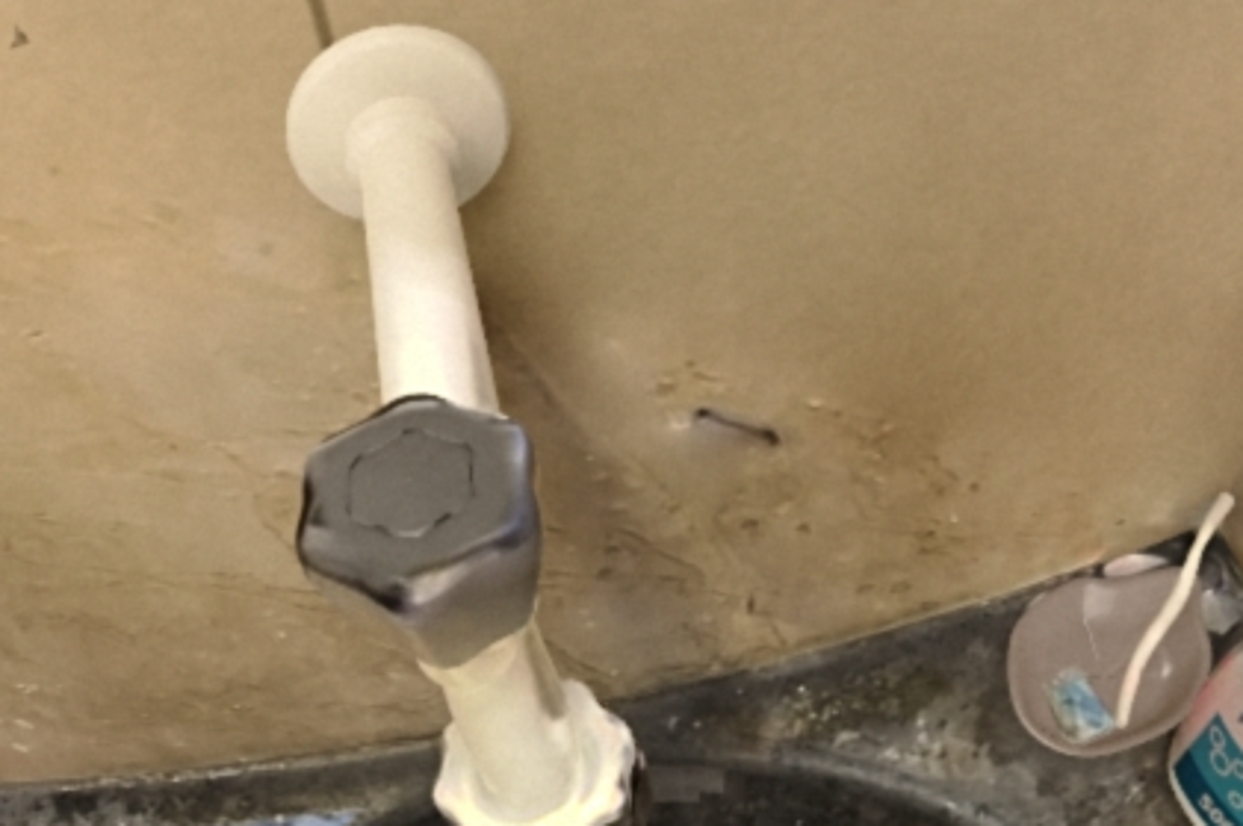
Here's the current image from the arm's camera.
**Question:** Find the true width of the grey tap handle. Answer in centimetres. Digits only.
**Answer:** 2.9

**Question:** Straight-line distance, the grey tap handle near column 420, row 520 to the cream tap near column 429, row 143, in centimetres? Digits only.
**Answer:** 12.4

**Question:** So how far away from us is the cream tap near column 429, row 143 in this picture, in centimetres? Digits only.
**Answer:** 23.1

